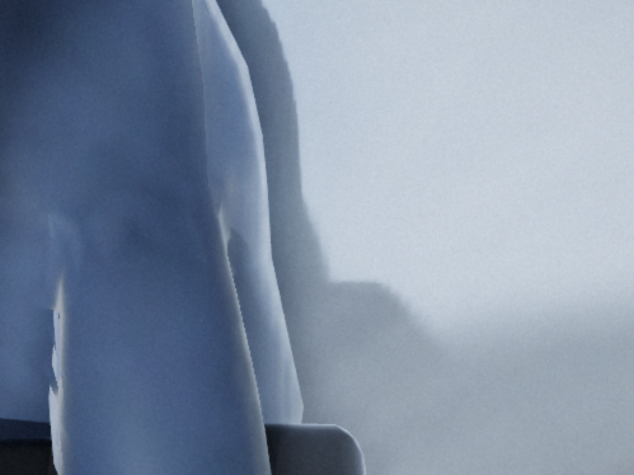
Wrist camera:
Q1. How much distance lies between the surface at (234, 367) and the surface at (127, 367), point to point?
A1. 5 mm.

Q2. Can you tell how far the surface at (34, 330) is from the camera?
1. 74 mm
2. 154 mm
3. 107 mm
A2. 1

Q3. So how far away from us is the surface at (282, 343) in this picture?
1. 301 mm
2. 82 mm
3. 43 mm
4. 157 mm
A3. 2

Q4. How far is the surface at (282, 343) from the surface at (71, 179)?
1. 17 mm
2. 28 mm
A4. 1

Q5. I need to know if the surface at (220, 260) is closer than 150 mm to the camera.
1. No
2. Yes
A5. 2

